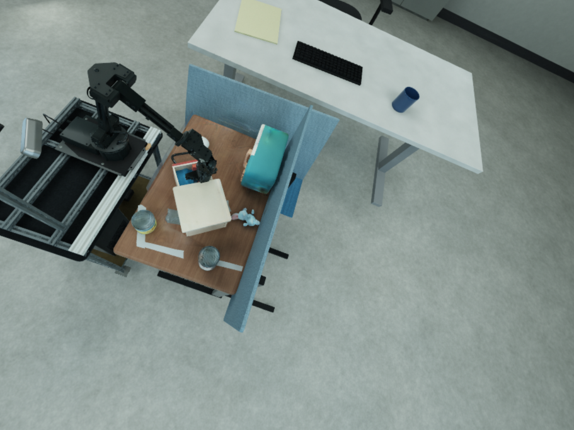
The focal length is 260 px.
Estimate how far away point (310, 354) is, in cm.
138.8
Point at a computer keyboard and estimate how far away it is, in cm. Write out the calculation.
Location: (333, 65)
Edges: (294, 49), (361, 76)
Size in pixels = sqrt((361 - 294)^2 + (76 - 49)^2) = 72 px
Physical size: about 35.5 cm
Depth = focal length * physical size / size in pixels = 260 * 35.5 / 72 = 128.2 cm
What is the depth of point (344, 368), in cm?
140.1
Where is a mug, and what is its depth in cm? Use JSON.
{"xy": [399, 102], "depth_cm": 121.8}
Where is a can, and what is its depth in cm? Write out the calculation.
Location: (146, 224)
Edges: (138, 211), (149, 233)
Size in pixels = sqrt((149 - 138)^2 + (233 - 211)^2) = 25 px
Physical size: about 8.0 cm
Depth = focal length * physical size / size in pixels = 260 * 8.0 / 25 = 83.2 cm
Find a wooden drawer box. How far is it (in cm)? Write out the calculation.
Location: (211, 209)
Edges: (177, 212), (226, 201)
Size in pixels = sqrt((226 - 177)^2 + (212 - 201)^2) = 50 px
Physical size: about 14.9 cm
Depth = focal length * physical size / size in pixels = 260 * 14.9 / 50 = 77.5 cm
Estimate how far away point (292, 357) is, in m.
1.362
